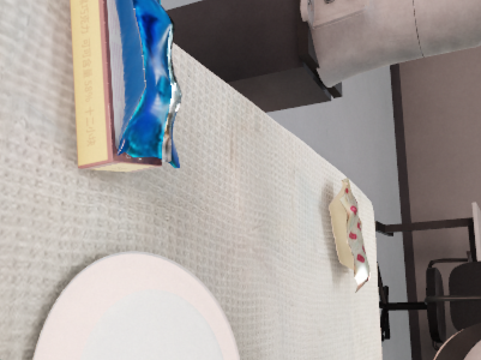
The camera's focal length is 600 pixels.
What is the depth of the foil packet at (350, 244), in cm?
86.1
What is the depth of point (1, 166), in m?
0.315
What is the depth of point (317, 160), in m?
0.837
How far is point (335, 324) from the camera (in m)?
0.849
